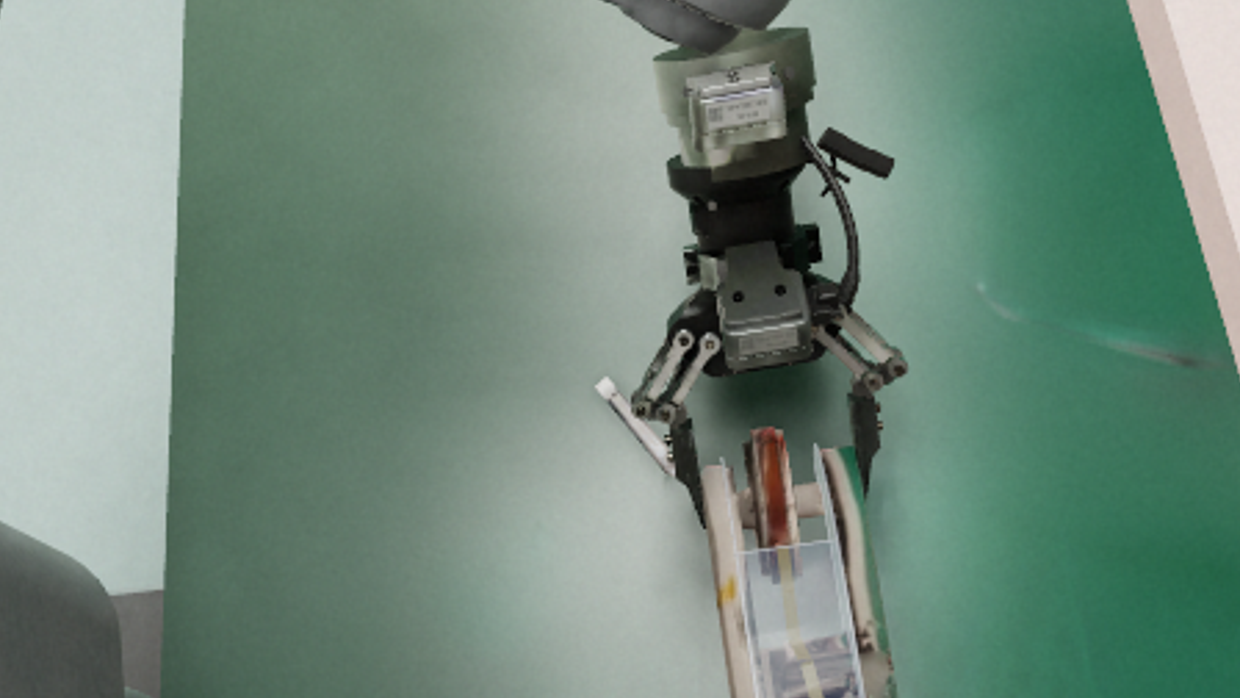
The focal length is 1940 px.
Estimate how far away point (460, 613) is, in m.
1.161
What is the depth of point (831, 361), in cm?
114.1
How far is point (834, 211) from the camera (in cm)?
115.5
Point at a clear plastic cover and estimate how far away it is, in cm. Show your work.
Location: (781, 652)
Endpoints: (744, 616), (849, 601)
Span in the image = √((849 - 744)² + (616 - 601)²) = 106 px
True span ≈ 4.9 cm
Distance = focal length · true span / span in the image = 1940 · 4.9 / 106 = 89.7 cm
